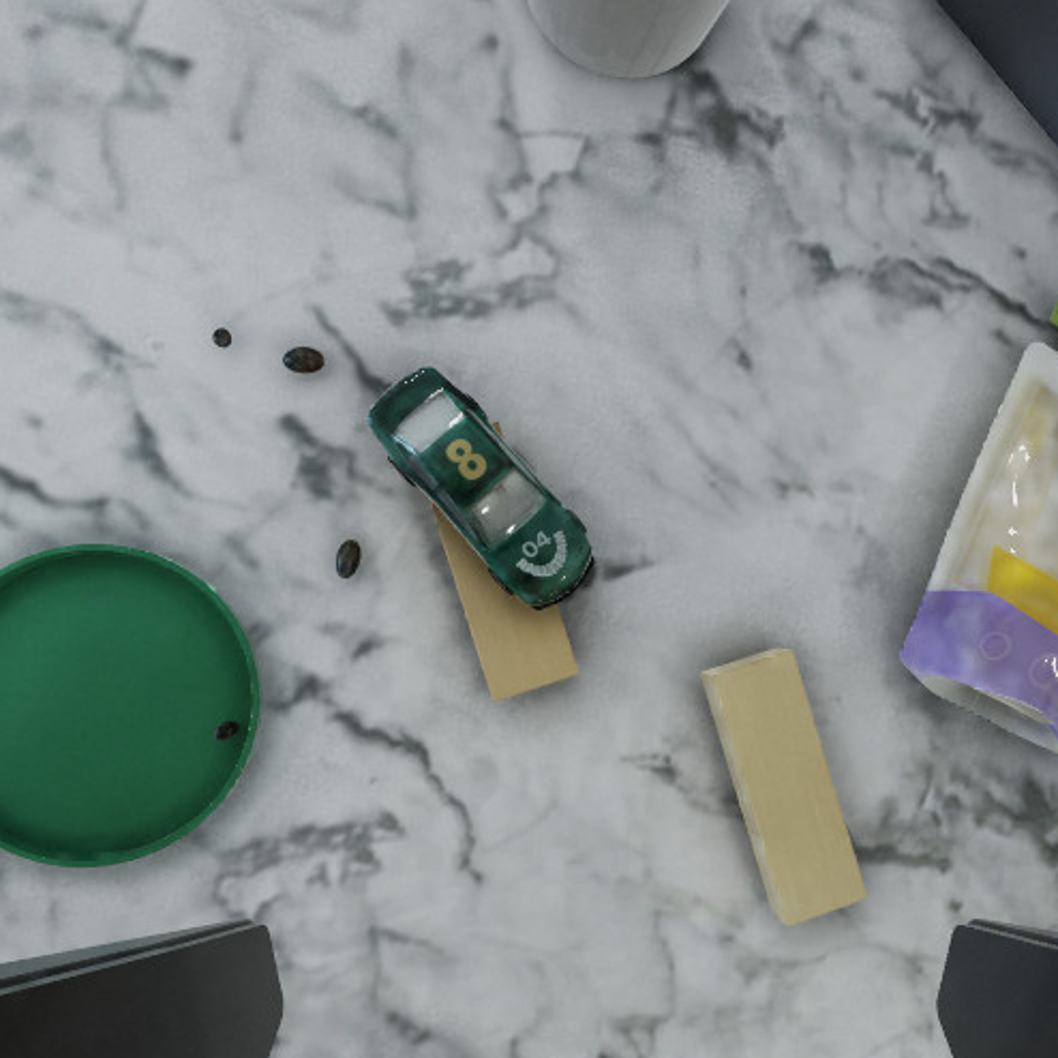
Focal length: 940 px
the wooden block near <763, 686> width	27 millimeters
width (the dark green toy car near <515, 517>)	25 millimeters
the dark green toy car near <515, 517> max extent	73 millimeters
